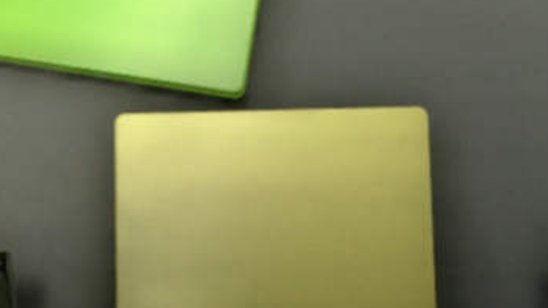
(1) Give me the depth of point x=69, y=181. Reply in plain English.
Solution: Estimated at 95 mm.
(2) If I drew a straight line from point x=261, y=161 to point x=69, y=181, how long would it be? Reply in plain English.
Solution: Best guess: 17 mm.
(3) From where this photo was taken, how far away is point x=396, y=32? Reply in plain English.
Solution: Approximately 97 mm.
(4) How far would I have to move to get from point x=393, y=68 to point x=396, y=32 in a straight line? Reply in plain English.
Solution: My estimate is 3 mm.
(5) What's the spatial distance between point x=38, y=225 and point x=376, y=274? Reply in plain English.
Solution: Around 30 mm.
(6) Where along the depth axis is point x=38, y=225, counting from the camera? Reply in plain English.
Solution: It's 94 mm away.
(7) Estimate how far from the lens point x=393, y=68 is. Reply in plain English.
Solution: Roughly 96 mm.
